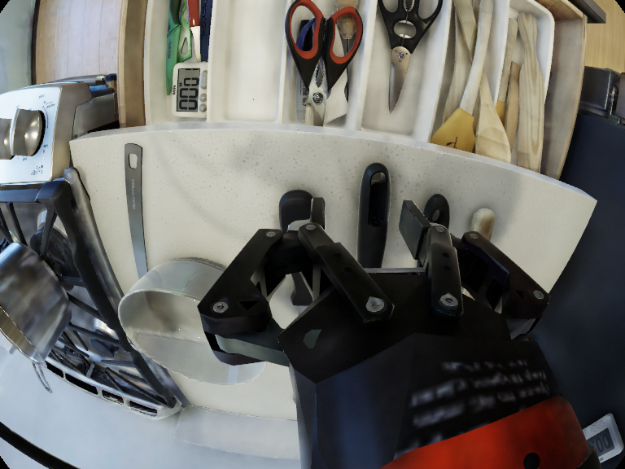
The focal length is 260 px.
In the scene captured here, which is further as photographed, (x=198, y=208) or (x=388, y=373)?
(x=198, y=208)

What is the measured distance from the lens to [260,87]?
0.310 m

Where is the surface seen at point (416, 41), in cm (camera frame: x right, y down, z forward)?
(13.1, -24.3, 25.3)

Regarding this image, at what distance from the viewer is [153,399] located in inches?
16.61

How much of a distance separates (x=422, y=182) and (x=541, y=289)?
15.3 centimetres

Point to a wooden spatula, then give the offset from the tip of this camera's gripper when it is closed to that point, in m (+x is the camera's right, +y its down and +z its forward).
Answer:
(533, 75), offset (0.294, -0.219, 0.070)

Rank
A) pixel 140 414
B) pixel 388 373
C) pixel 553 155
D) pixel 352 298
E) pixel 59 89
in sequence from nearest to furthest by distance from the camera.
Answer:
pixel 388 373, pixel 352 298, pixel 59 89, pixel 553 155, pixel 140 414

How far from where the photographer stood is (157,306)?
302 millimetres

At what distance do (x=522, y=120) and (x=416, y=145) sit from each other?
0.254 meters

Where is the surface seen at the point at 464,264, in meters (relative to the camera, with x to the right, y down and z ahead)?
(0.078, 0.015, 0.120)

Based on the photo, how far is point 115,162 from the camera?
0.675ft

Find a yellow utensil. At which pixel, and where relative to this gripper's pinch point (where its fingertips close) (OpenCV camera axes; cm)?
(456,129), offset (14.7, -11.4, 10.5)

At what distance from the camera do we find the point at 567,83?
0.210m

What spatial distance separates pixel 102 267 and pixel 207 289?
186 millimetres

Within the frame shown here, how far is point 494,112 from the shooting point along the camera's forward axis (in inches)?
10.50

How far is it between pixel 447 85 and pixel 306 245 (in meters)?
0.342

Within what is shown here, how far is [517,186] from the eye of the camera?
21.3 cm

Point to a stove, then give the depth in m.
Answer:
(54, 204), 0.183 m

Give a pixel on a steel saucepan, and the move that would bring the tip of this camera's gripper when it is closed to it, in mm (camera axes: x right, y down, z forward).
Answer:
(32, 319), offset (-373, 120, 6)

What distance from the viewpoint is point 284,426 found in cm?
51.3
